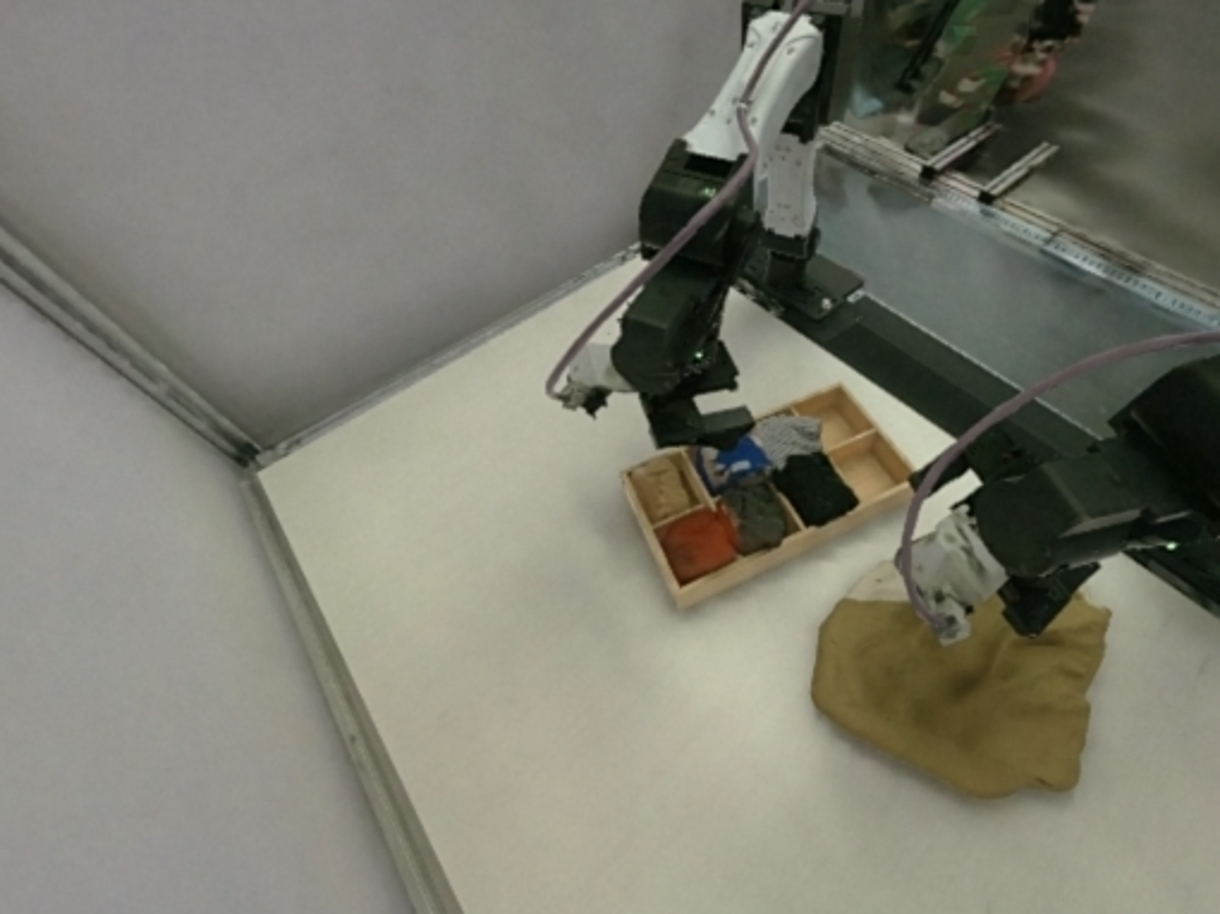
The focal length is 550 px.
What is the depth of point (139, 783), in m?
0.313
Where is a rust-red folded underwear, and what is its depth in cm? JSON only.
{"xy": [699, 539], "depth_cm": 58.0}
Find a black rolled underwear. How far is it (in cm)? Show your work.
Pixel: (824, 503)
Opposite edges: (789, 454), (836, 519)
Size in the image = √((836 − 789)² + (519 − 454)²) = 80 px
True size ≈ 8.5 cm
Distance from the camera = focal length × true size ÷ size in the image = 550 × 8.5 ÷ 80 = 58.4 cm
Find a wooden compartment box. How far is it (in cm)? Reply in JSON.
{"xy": [857, 429], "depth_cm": 70.9}
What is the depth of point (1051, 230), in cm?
98.5
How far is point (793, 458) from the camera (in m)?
0.620
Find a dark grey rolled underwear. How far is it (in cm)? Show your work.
Pixel: (757, 518)
Opposite edges: (742, 486), (760, 552)
Size in the image = √((760 − 742)² + (552 − 486)²) = 68 px
True size ≈ 7.5 cm
Distance from the camera = focal length × true size ÷ size in the image = 550 × 7.5 ÷ 68 = 60.7 cm
